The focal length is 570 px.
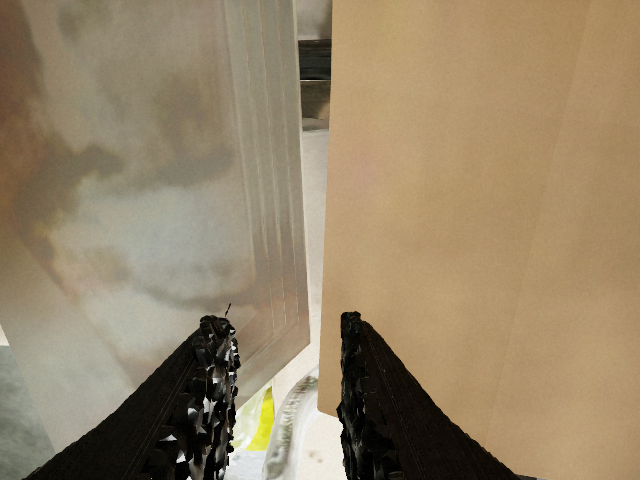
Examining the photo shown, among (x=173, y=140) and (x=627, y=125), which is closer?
(x=627, y=125)

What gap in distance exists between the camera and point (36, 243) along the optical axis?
0.139 metres

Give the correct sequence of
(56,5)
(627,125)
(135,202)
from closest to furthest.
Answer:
(627,125), (56,5), (135,202)

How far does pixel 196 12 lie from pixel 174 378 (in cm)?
7.2

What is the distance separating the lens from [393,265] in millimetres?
117

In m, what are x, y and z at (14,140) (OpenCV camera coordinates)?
(-0.067, -0.022, 0.125)

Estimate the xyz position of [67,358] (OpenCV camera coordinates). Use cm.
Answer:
(-7.1, 3.3, 16.0)

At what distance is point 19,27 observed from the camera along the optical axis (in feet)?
0.367

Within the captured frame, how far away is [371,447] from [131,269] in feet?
0.320

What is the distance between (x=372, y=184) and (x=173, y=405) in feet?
0.197

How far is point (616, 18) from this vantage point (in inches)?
3.09

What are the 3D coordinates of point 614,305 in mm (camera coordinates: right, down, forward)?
(52, 12, 101)

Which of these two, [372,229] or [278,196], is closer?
[372,229]

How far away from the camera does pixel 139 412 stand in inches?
2.50

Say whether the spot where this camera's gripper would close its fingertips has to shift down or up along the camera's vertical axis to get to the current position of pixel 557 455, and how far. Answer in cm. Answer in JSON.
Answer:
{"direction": "down", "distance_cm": 2.7}

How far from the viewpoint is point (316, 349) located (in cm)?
21.4

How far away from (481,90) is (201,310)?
0.301ft

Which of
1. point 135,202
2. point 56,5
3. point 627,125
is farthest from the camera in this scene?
point 135,202

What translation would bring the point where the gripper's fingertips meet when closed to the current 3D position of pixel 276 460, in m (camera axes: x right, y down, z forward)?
(-0.006, 0.040, 0.051)

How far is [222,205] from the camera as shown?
0.133 metres

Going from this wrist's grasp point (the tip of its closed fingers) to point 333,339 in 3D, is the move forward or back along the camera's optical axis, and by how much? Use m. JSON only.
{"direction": "forward", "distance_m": 0.035}

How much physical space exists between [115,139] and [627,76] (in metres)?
0.098

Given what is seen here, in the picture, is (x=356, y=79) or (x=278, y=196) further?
(x=278, y=196)

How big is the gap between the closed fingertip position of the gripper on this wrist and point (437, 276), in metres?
0.033

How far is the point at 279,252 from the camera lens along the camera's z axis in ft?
0.468

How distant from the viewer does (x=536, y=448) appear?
123 millimetres

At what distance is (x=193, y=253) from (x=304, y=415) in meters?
0.064
